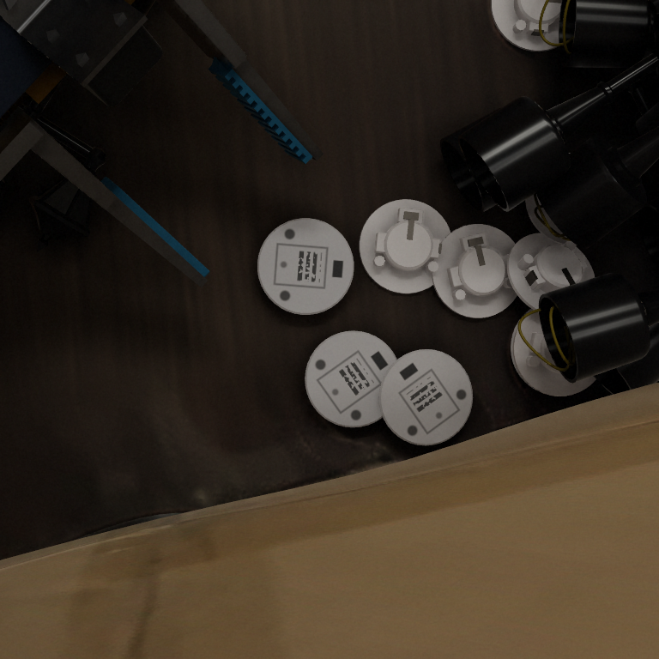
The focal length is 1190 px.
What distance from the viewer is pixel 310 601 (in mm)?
240

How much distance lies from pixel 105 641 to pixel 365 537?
2.47 inches

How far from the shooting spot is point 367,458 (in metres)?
0.490

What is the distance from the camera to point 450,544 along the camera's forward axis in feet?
0.836

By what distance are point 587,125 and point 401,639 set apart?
0.328m

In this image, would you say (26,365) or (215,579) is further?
(26,365)

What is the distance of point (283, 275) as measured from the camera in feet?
1.568

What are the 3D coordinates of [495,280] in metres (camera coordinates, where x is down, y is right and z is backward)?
(-0.020, 0.067, -0.483)

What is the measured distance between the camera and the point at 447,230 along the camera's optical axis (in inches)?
19.30

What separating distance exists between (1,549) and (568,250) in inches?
10.17

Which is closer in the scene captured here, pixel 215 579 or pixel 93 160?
pixel 215 579

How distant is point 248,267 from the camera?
0.487 metres

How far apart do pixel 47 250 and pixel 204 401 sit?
88 mm

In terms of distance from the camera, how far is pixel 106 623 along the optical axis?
24.6cm

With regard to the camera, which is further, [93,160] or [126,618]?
[93,160]

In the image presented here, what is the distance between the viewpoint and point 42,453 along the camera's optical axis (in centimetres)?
48.1

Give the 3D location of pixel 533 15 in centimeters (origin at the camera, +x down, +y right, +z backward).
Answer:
(-12.8, 8.3, -48.6)
